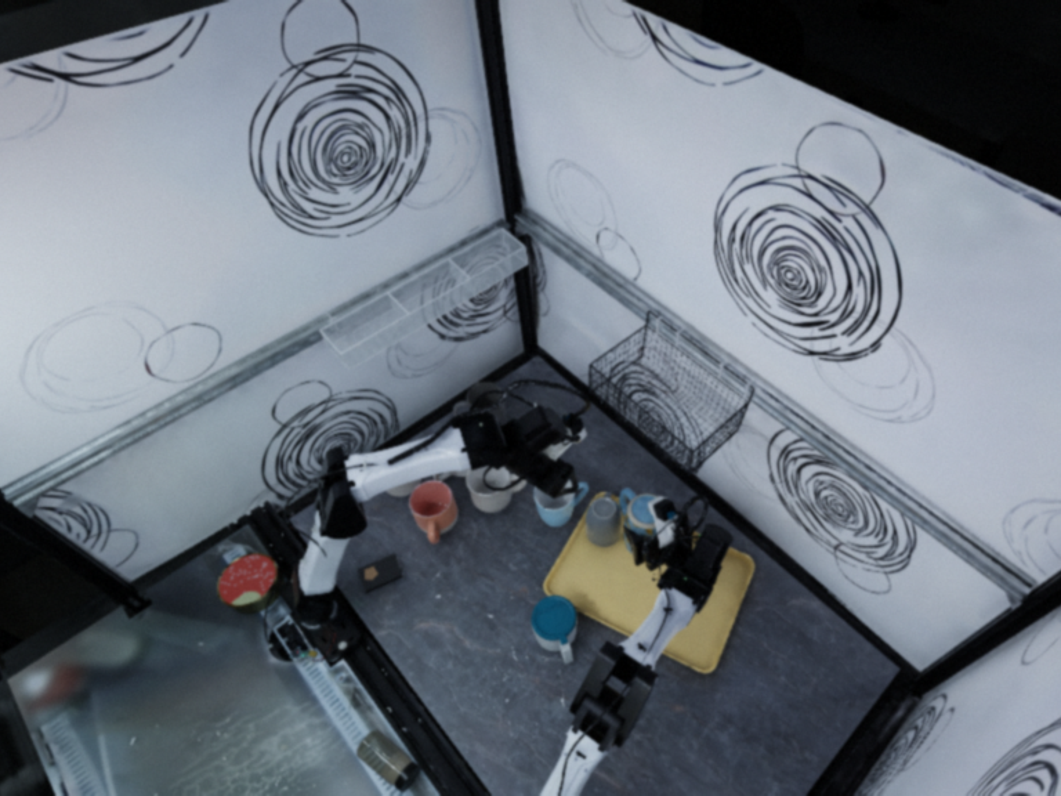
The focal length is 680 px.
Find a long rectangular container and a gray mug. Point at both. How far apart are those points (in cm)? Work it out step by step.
Long rectangular container: at (384, 315), depth ≈ 138.0 cm
Gray mug: at (607, 512), depth ≈ 139.9 cm
Offset in the image plane ≈ 60.4 cm
Depth offset = 139.9 − 138.0 = 1.9 cm
Straight-line distance = √(offset in the image plane² + depth offset²) = √(60.4² + 1.9²) = 60.4 cm
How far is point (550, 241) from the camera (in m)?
1.426
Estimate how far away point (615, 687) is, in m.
1.289
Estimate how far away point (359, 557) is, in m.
1.429
